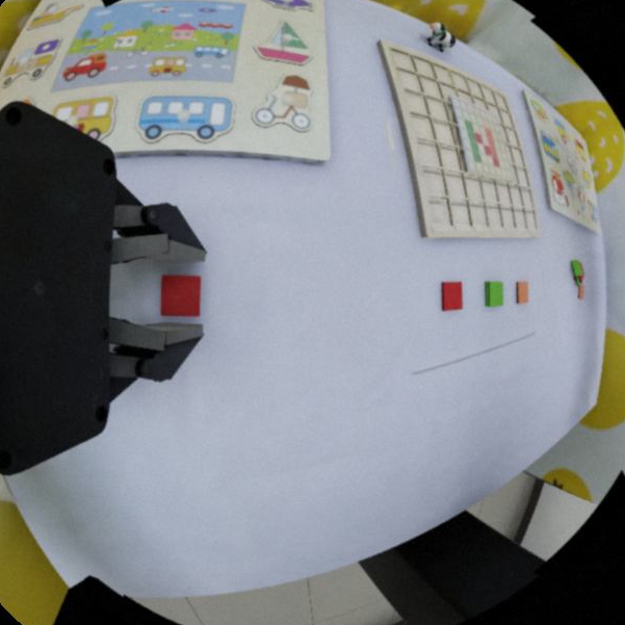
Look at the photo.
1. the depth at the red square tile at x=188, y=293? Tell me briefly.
That's 17.9 cm.
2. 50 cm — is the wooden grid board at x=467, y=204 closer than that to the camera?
yes
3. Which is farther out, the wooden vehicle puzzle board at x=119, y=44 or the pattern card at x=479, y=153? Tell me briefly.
The pattern card.
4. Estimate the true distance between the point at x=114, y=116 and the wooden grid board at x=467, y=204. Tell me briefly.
30.9 cm or so.
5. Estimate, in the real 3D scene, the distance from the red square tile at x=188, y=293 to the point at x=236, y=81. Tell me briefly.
About 16.0 cm apart.
